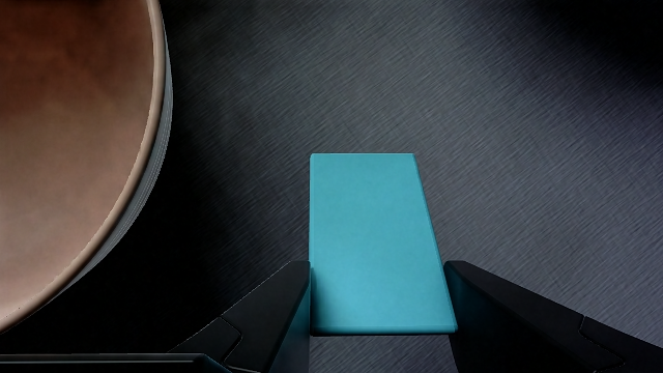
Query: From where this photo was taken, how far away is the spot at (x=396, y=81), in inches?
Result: 8.4 in
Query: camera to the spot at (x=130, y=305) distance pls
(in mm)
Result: 201 mm
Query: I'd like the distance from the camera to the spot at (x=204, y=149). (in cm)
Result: 20.8 cm
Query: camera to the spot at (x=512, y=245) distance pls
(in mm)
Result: 208 mm
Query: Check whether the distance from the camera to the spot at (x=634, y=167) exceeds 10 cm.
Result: Yes
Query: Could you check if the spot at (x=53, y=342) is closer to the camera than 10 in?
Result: Yes
